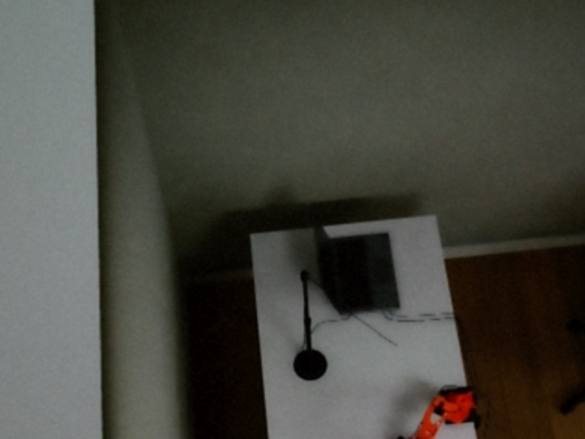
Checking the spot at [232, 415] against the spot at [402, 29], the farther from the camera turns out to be the spot at [232, 415].
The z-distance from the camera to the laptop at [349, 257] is 4.7m.
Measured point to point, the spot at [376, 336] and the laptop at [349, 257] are 0.3m apart.
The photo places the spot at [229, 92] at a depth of 4.4m.
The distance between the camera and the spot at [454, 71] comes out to 4.4m.
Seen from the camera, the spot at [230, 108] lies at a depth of 4.5m.
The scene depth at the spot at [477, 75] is 4.5m.
